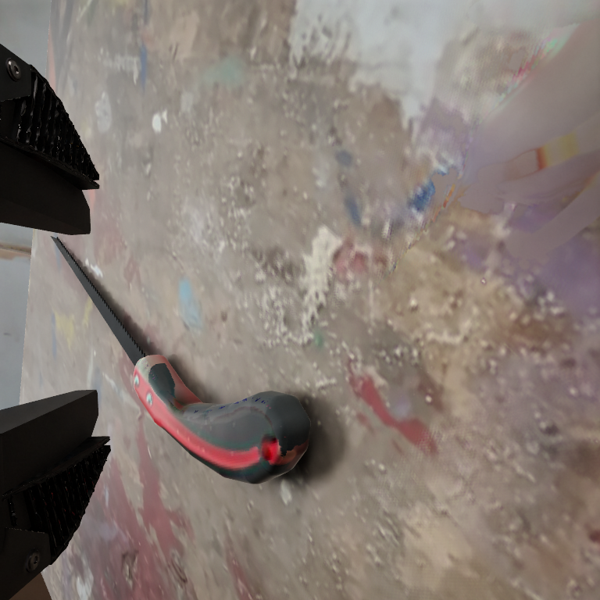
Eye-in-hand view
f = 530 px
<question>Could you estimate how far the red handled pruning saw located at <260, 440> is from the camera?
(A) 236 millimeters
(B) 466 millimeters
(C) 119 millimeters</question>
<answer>(A)</answer>
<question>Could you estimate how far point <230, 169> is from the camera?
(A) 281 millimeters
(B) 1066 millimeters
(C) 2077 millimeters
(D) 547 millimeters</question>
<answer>(A)</answer>
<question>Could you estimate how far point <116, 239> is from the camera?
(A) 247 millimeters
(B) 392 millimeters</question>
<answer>(B)</answer>
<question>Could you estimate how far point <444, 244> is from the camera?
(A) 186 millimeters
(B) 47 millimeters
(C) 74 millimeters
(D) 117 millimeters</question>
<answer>(A)</answer>
